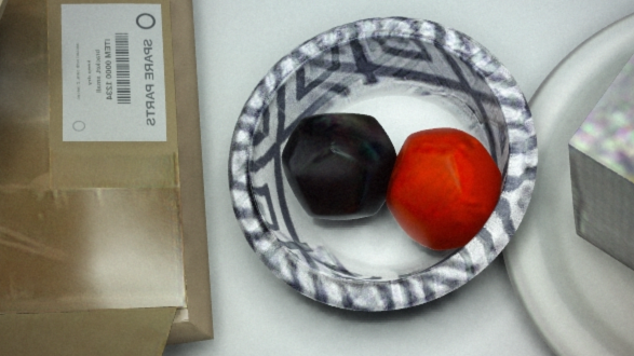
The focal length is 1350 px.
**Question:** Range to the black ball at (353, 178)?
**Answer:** 25.3 inches

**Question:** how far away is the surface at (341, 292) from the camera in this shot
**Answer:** 25.1 inches

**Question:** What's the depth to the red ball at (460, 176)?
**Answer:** 24.7 inches

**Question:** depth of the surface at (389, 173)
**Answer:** 25.8 inches

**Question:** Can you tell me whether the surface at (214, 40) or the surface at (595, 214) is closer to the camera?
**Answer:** the surface at (595, 214)

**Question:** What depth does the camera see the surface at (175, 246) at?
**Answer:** 25.6 inches

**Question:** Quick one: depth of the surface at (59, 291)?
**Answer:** 24.9 inches

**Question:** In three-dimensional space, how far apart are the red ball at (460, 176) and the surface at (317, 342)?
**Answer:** 4.5 inches

